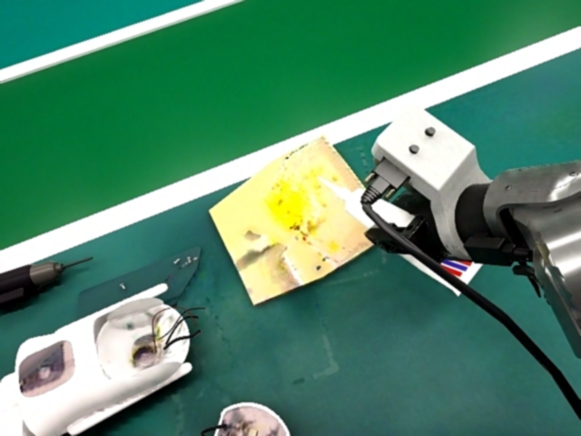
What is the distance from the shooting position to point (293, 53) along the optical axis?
65.9 centimetres

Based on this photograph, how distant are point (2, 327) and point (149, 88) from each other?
0.409 m

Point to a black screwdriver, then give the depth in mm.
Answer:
(14, 282), 438 mm

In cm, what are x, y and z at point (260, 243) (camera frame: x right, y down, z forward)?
(-3.5, 2.9, 45.1)

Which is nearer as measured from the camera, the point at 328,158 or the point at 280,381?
the point at 280,381

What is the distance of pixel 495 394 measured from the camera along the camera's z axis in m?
0.340

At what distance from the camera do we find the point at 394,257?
16.73 inches

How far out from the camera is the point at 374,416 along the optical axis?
1.125 ft

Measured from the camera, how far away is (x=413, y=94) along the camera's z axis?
0.563 meters

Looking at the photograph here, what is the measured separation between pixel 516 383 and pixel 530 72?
0.432 meters

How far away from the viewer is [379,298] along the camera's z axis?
40.2 centimetres

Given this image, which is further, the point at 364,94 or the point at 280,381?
the point at 364,94

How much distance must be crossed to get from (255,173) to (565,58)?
46.8 cm

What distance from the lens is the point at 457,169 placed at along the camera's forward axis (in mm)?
272

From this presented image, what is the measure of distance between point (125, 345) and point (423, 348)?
0.942 feet

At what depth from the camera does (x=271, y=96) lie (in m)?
0.603

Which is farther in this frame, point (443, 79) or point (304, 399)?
point (443, 79)

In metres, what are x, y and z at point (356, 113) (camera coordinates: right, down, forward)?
(0.092, -0.146, 0.557)
